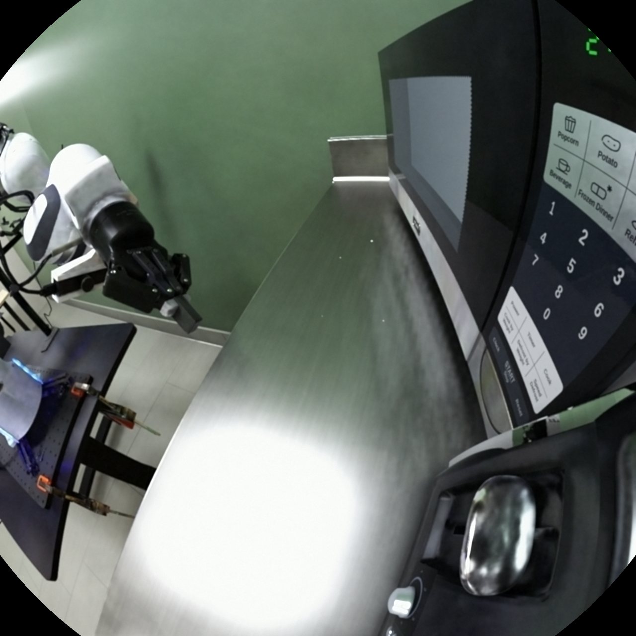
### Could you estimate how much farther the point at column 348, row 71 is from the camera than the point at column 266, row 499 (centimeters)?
21.6

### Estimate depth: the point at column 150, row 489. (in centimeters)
18.3

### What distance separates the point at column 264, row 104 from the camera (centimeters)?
48.6

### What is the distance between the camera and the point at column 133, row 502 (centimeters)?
87.7

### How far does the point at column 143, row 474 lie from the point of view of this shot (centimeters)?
54.2

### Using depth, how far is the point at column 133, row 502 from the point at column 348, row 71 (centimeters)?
173.1

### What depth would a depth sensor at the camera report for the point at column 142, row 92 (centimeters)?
48.2

